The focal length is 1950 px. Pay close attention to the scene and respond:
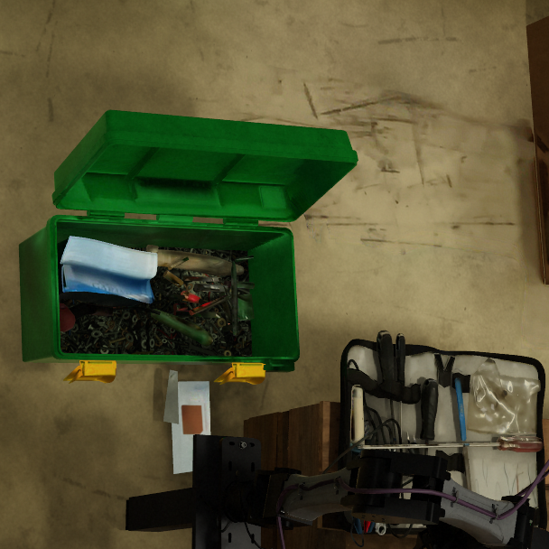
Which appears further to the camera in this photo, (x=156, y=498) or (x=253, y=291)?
(x=253, y=291)

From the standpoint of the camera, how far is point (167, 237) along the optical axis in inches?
130.08

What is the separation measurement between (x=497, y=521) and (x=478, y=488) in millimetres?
527

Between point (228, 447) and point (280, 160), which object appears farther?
point (280, 160)

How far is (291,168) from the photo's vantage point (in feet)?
10.758

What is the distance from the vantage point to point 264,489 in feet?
9.710

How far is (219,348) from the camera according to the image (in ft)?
11.104

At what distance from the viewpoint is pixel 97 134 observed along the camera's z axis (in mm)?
2986

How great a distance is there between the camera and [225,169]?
127.37 inches

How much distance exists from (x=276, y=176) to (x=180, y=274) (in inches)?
9.61

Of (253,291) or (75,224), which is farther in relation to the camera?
(253,291)

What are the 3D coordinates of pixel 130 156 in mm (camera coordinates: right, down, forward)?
(-231, -189, 3130)

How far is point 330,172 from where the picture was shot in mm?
3228

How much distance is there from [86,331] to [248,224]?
32.7cm

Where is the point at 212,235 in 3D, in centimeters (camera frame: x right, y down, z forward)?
(-10.5, -6.7, 331.1)

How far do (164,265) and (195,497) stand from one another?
0.488 m

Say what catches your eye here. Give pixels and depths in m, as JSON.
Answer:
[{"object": "long red handled screwdriver", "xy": [538, 442], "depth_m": 3.339}, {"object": "green toolbox", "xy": [266, 172], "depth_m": 3.275}, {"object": "clear plastic bag", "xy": [497, 398], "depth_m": 3.331}, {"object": "blue white packet", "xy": [102, 276], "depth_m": 3.218}]

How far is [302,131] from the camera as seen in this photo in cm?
313.6
